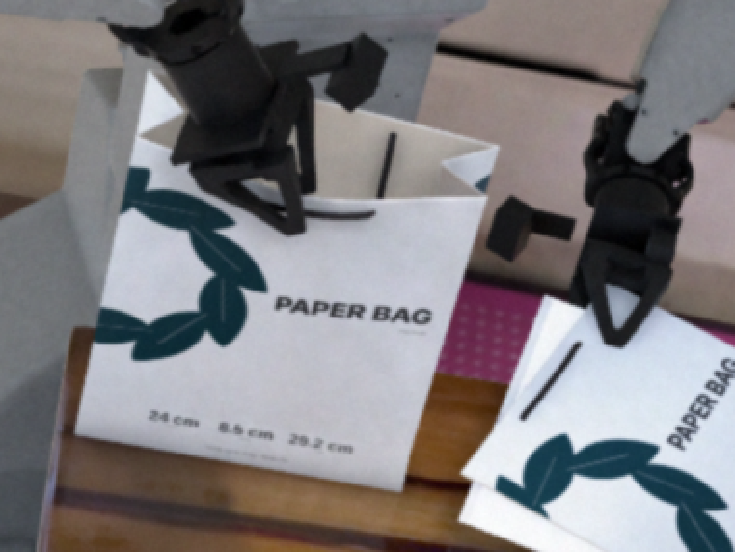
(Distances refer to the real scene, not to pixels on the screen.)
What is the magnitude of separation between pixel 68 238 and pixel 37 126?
643 millimetres

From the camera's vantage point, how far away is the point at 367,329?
2332 mm

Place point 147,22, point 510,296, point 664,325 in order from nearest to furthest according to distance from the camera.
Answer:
1. point 147,22
2. point 664,325
3. point 510,296

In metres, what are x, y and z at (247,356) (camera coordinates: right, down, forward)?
(-0.083, 0.055, 2.357)

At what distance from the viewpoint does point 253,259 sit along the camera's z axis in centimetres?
228.0

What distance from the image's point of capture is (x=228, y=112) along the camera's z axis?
2158 millimetres

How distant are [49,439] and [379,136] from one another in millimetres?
785

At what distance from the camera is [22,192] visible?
3.721m

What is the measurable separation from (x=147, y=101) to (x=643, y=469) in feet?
1.494

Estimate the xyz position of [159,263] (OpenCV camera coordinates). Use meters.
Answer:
(-0.141, -0.008, 2.301)

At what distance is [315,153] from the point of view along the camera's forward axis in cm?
232.3

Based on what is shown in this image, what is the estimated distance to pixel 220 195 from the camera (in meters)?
2.194

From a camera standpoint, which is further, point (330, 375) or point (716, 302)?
point (716, 302)

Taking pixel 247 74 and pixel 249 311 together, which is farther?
pixel 249 311

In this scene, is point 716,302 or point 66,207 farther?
point 716,302

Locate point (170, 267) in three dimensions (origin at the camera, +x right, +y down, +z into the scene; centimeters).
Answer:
(-13.3, -0.6, 230.1)

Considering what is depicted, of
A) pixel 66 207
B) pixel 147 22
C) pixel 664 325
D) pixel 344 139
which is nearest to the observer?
pixel 147 22

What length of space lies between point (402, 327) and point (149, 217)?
194 mm

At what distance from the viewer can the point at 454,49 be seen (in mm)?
3531

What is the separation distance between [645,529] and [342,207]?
35.1cm

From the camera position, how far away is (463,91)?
11.721ft

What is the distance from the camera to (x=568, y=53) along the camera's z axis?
3525 millimetres

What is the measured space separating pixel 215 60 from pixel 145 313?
263 millimetres
